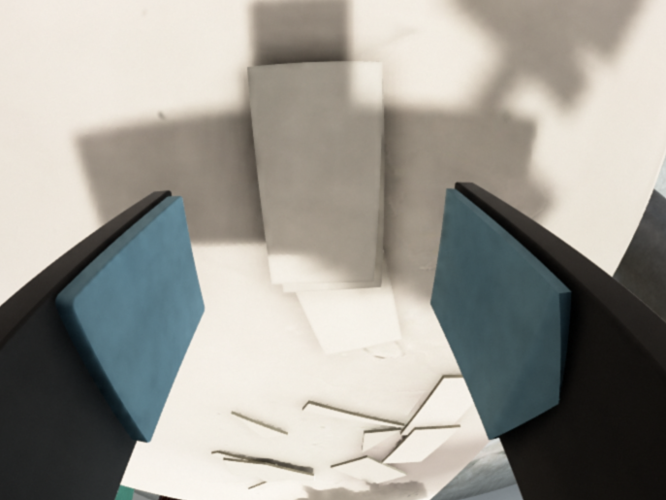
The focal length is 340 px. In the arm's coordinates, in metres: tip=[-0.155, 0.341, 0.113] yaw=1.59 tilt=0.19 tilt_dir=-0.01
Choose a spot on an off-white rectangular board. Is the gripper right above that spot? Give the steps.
Off-white rectangular board: pixel (313, 200)
Spot straight below the gripper: (314, 182)
Error right in the image ≈ 0.000 m
Error up in the image ≈ -0.006 m
Image right, in the arm's axes = (cos(yaw), sin(yaw)) = (cos(1.59), sin(1.59)) = (-0.019, 1.000)
Image up, in the arm's axes = (-sin(yaw), cos(yaw)) = (-1.000, -0.019)
Move = error right × image right + error up × image up = 0.000 × (-0.019, 1.000) + (-0.006) × (-1.000, -0.019) = (0.006, 0.000) m
Goal = tip + move = (-0.155, 0.341) + (0.006, 0.000) = (-0.149, 0.341) m
Length of the move = √(0.006² + 0.000²) = 0.006 m
Lined up (within 0.02 m)? 0.006 < 0.02, so yes
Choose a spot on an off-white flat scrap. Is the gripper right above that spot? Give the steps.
Off-white flat scrap: pixel (275, 473)
Spot straight below the gripper: (314, 182)
Error right in the image ≈ -0.042 m
Error up in the image ≈ -0.250 m
Image right, in the arm's axes = (cos(yaw), sin(yaw)) = (cos(1.59), sin(1.59)) = (-0.019, 1.000)
Image up, in the arm's axes = (-sin(yaw), cos(yaw)) = (-1.000, -0.019)
Move = error right × image right + error up × image up = -0.042 × (-0.019, 1.000) + (-0.250) × (-1.000, -0.019) = (0.251, -0.037) m
Goal = tip + move = (-0.155, 0.341) + (0.251, -0.037) = (0.096, 0.304) m
Length of the move = √(0.251² + (-0.037)²) = 0.254 m
Lined up (within 0.02 m)? 0.254 ≥ 0.02, so no
